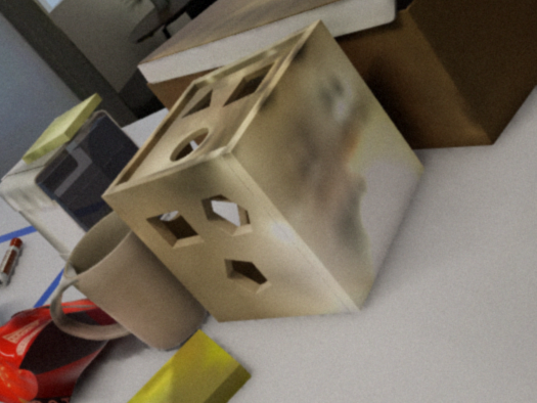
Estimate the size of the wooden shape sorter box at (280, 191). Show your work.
Real size ≈ 19.6 cm
Opposite edges: (182, 284), (378, 101)
Apparent size = √((378 − 182)² + (284 − 101)²) = 268 px
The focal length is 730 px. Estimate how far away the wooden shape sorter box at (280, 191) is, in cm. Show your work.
Distance = focal length × real size / apparent size = 730 × 19.6 / 268 = 53.4 cm
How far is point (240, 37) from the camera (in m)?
0.63
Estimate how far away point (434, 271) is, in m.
0.46
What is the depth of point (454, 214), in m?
0.49
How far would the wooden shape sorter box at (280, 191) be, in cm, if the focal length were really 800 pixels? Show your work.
Distance = focal length × real size / apparent size = 800 × 19.6 / 268 = 58.5 cm
